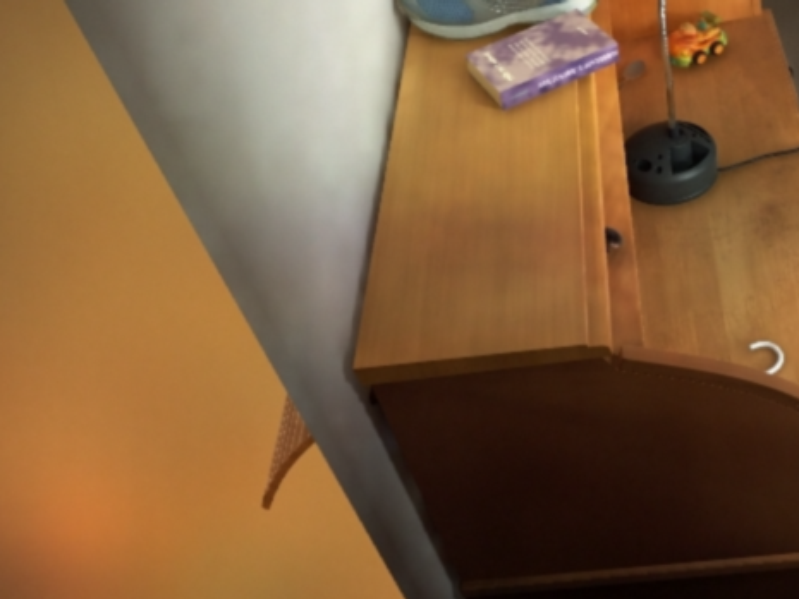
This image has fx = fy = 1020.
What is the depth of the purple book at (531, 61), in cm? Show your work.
Physical span ≈ 17.0 cm
Opposite edges: (479, 84), (604, 31)
Span in pixels = √((604 - 479)² + (84 - 31)²) = 136 px
Distance = focal length × physical span / span in pixels = 1020 × 17.0 / 136 = 127.5 cm
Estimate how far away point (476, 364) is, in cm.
98.0
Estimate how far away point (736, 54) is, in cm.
198.6
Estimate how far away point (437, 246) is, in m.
1.089
